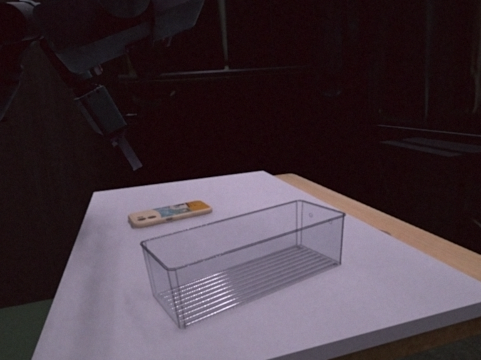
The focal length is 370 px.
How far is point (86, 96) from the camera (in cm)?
60.4
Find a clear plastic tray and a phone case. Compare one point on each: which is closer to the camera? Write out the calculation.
Clear plastic tray: pixel (300, 249), depth: about 46.2 cm
Phone case: pixel (176, 215), depth: about 74.3 cm
Compare the depths: 46.2 < 74.3
Answer: clear plastic tray
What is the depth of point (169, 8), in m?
0.350
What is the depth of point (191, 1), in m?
0.355
